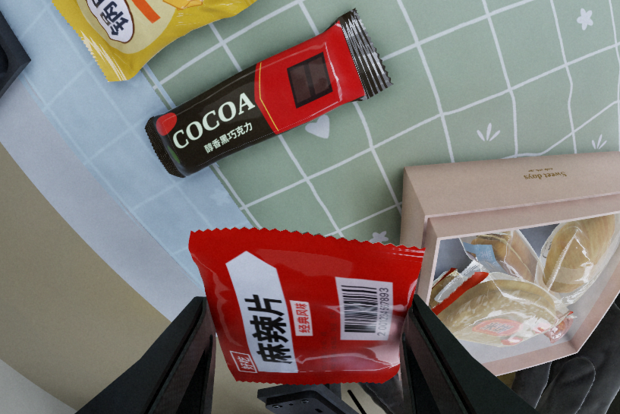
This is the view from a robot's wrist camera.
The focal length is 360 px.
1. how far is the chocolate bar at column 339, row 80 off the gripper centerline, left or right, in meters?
Estimate: 0.015 m to the right.
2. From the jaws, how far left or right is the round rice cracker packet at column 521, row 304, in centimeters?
Estimate: 13.1 cm to the right.
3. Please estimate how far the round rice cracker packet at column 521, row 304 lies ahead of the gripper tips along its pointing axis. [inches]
The round rice cracker packet at column 521, row 304 is 2.0 in ahead.
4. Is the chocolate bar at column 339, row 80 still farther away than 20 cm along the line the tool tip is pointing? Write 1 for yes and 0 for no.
0
